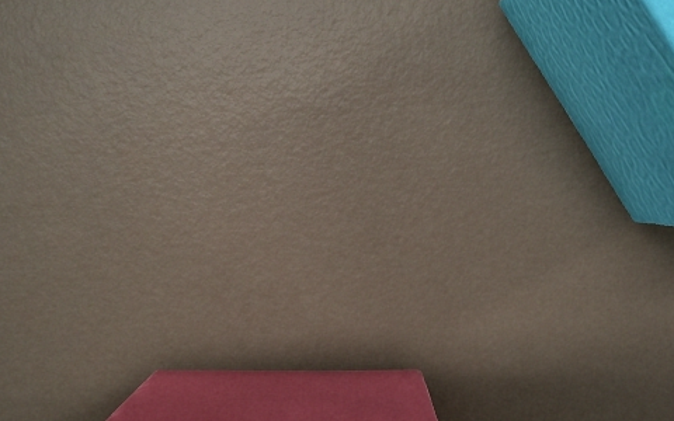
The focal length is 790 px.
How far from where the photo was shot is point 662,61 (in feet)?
0.41

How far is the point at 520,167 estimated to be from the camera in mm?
179

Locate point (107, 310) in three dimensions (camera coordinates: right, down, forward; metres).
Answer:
(-0.053, 0.023, 0.180)

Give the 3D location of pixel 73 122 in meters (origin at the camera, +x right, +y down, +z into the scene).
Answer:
(-0.060, -0.020, 0.179)

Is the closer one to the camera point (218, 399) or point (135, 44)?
point (218, 399)

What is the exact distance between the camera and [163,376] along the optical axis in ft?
0.57

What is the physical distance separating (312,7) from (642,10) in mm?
78

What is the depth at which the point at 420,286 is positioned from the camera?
180 mm

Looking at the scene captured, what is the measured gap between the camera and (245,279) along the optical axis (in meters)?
0.18

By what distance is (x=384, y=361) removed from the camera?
0.18 metres

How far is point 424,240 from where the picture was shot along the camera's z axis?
0.590 ft

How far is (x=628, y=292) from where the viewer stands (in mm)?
180

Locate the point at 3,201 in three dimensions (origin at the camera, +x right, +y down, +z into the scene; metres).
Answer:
(-0.077, -0.002, 0.179)

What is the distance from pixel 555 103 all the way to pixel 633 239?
1.41 inches

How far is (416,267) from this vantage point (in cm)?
18.0

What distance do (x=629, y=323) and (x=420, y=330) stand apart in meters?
0.05

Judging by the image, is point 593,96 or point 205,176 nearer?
point 593,96

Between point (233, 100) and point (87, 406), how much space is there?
3.08 inches

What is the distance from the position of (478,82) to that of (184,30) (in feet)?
0.22

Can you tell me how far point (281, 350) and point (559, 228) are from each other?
0.228ft

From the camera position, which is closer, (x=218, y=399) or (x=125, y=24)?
(x=218, y=399)
